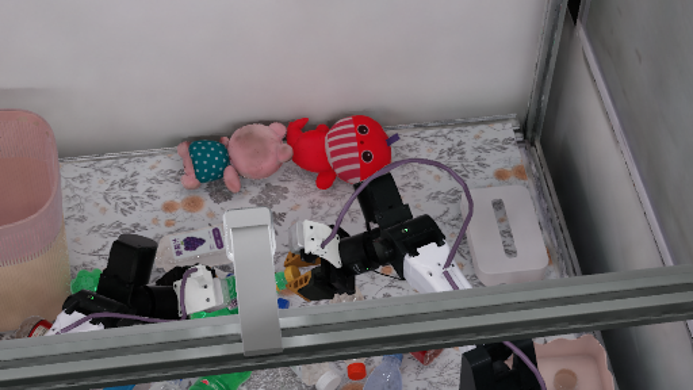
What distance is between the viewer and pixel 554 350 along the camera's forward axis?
2131 millimetres

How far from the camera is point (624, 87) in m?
2.18

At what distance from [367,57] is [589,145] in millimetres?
450

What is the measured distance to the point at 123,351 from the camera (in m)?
1.04

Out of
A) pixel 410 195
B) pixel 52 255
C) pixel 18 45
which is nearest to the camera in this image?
pixel 52 255

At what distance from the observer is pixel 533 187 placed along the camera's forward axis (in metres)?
2.40

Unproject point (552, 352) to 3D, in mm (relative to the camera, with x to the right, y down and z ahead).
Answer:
(341, 261, 2137)

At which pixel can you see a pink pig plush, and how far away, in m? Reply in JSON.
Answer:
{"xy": [265, 149], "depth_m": 2.332}

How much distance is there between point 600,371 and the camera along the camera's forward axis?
2122mm

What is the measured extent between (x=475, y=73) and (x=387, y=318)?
1.41 metres

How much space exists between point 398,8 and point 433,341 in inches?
50.16

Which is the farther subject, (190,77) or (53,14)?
(190,77)

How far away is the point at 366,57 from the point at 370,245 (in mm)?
597

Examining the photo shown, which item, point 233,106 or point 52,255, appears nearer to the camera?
point 52,255

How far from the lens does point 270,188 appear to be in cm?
237.1

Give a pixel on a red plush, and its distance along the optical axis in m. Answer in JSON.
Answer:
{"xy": [352, 163], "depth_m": 2.318}

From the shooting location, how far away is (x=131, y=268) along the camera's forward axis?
1782 millimetres

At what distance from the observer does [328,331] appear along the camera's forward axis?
106.1 cm

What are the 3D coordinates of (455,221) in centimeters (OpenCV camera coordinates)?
(19.6, 4.8, 233.0)
